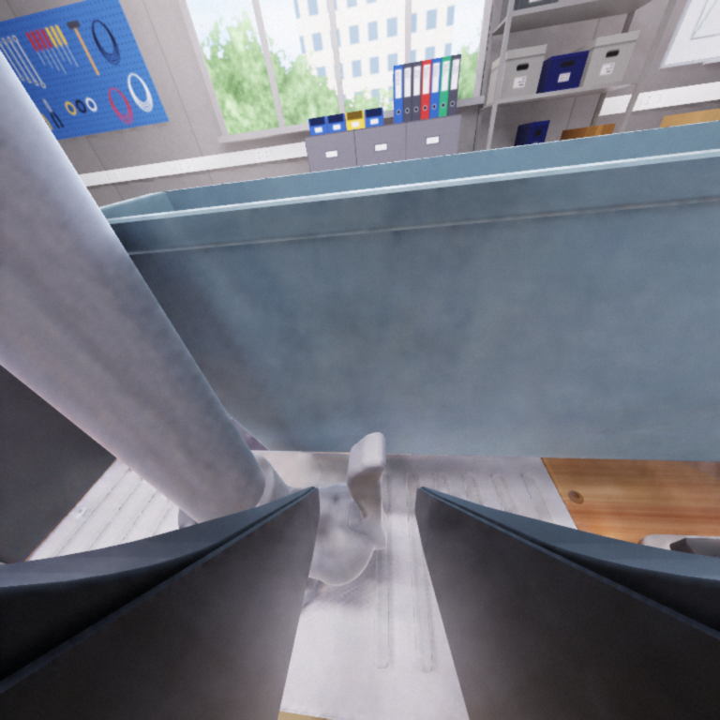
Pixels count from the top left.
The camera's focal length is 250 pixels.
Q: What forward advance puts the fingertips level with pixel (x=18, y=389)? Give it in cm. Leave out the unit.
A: 7.0
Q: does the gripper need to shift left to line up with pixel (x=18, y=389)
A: Yes.
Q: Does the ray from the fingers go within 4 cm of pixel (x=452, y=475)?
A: No.
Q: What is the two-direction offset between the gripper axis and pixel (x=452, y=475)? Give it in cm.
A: 5.8 right, 5.4 down
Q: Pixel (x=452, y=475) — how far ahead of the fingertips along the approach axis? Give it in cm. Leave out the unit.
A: 6.1
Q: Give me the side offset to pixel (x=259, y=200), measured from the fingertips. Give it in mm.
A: 37 left
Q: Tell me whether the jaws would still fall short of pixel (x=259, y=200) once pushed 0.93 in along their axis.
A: Yes.
